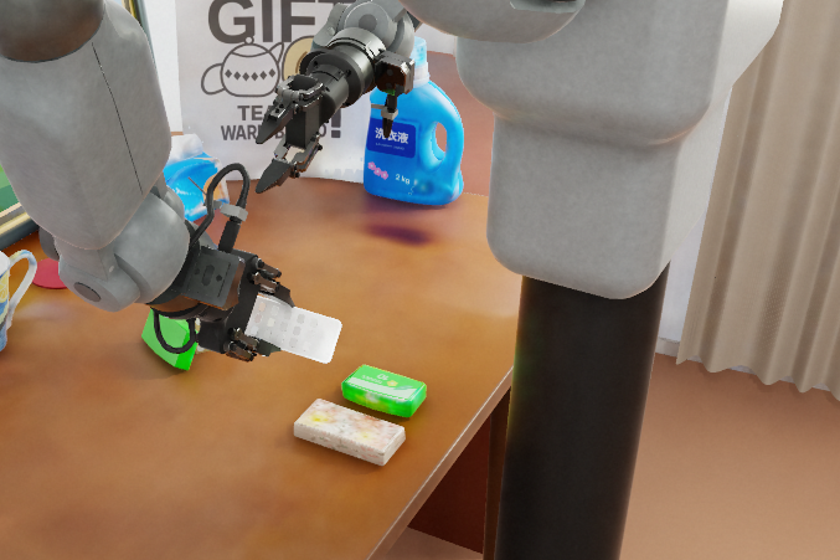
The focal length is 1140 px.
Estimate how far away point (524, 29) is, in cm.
71.5
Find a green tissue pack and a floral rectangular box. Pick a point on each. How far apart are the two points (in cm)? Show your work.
Green tissue pack: pixel (377, 396), depth ≈ 120.8 cm
Floral rectangular box: pixel (321, 419), depth ≈ 117.2 cm
Difference in the image plane ≈ 6.2 cm
Depth difference = 120.8 - 117.2 = 3.6 cm
Total distance = √(difference in the image plane² + depth difference²) = √(6.2² + 3.6²) = 7.2 cm
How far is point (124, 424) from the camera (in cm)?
119.1
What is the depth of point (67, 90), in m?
0.63
